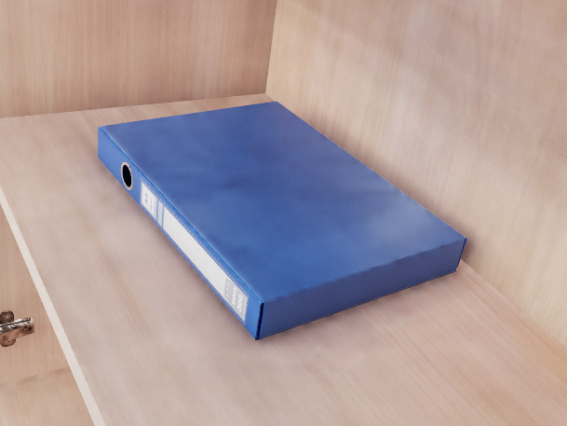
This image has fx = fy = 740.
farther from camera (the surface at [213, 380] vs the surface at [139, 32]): surface at [139, 32]
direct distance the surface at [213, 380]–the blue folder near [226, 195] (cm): 20
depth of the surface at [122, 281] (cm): 61
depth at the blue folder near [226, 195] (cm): 68
